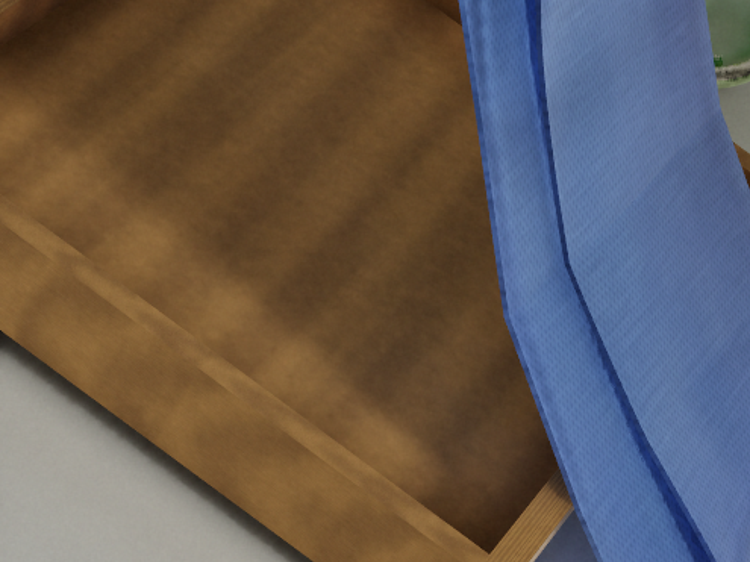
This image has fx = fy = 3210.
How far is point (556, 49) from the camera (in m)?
0.75
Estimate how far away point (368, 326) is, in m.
0.79
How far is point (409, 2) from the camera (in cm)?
90.5
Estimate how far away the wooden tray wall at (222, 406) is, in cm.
76.6
